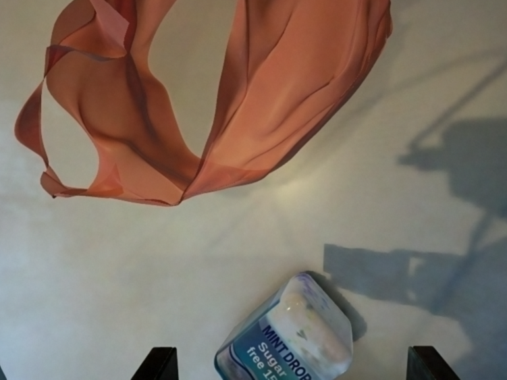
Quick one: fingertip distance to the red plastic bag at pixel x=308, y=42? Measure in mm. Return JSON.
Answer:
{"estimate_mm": 127}
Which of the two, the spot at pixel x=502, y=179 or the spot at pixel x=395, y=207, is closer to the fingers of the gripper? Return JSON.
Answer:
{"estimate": "spot at pixel x=395, y=207"}
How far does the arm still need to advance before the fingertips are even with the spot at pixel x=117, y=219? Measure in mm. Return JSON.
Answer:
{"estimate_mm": 168}
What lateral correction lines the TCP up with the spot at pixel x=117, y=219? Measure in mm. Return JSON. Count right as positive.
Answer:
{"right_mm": -184}
